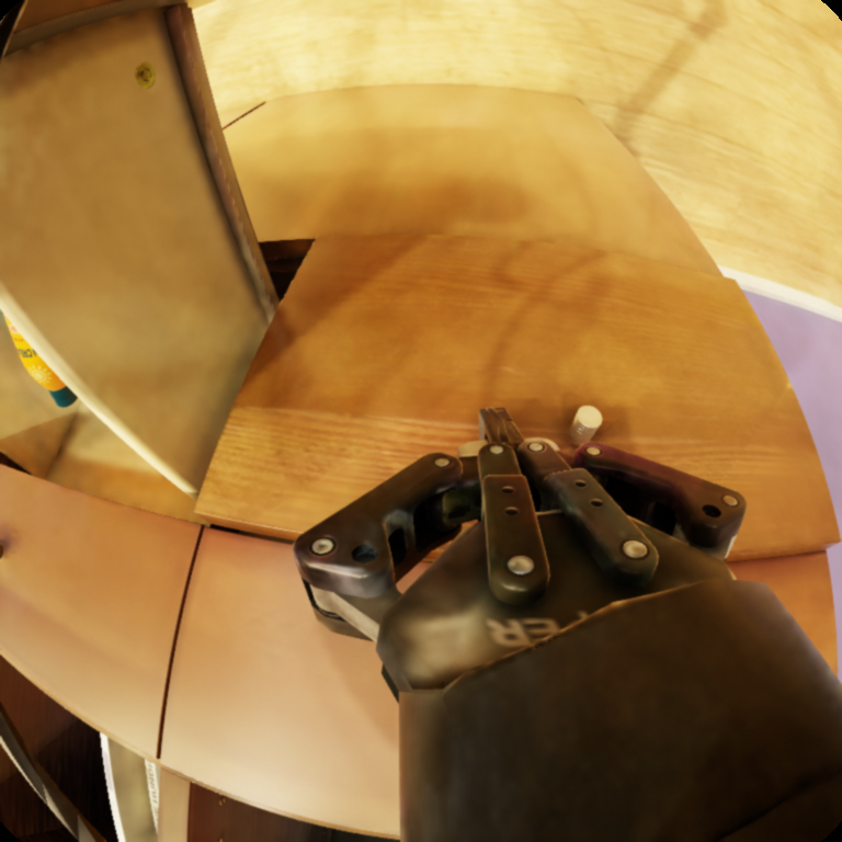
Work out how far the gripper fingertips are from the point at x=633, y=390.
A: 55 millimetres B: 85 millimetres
B

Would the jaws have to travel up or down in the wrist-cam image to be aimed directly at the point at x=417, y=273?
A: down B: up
B

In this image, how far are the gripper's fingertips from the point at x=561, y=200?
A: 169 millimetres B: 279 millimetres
B

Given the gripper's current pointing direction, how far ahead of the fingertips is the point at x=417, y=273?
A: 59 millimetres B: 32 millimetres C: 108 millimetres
C

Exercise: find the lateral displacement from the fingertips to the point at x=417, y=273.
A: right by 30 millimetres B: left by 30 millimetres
B

